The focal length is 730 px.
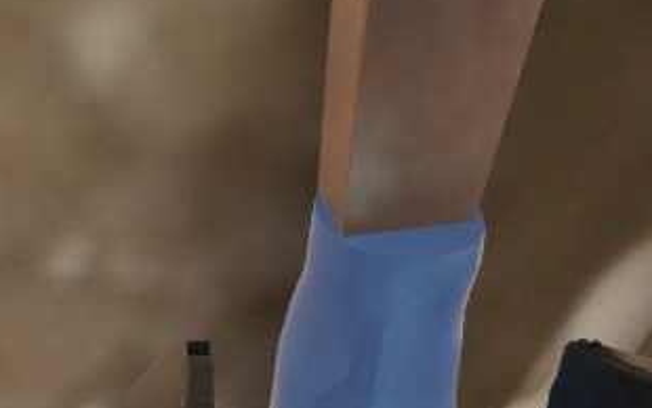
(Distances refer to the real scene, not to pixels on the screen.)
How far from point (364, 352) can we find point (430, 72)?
0.094ft

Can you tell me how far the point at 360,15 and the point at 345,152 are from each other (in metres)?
0.012

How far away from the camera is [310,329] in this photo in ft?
0.257

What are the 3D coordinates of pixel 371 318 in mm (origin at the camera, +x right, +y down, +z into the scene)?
(4, 11, 72)

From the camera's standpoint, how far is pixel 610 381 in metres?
0.075

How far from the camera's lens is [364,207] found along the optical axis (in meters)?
0.068

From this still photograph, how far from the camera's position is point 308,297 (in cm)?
7.7

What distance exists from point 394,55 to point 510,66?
0.010 meters

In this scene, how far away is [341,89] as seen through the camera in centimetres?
6.4

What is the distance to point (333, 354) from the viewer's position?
0.252 ft

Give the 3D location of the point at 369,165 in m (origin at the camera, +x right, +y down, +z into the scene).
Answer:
(0.003, -0.003, 0.066)

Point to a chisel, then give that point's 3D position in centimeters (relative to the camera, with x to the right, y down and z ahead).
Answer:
[409, 45], at (0.6, -1.2, 6.0)

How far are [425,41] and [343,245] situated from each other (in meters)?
0.020

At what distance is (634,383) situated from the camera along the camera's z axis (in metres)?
0.071

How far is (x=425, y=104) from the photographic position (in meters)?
0.064
